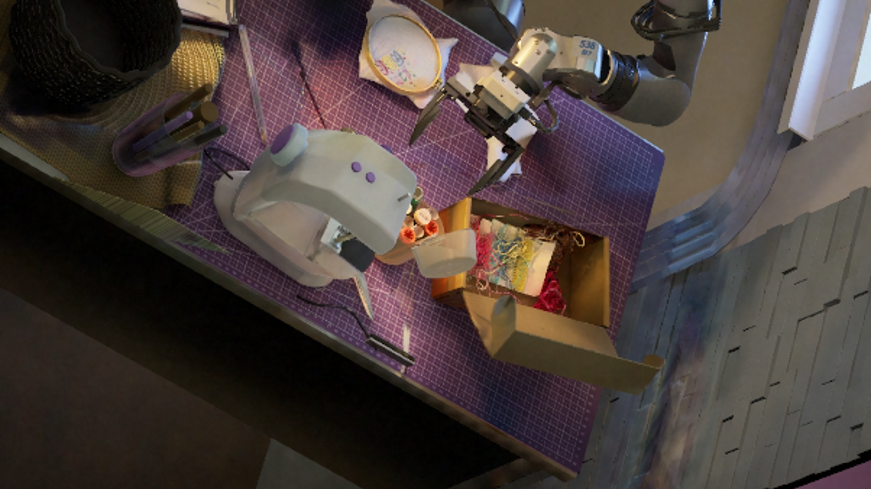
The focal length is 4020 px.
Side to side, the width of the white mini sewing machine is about 0.23 m.
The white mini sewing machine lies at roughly 4.46 m from the camera.
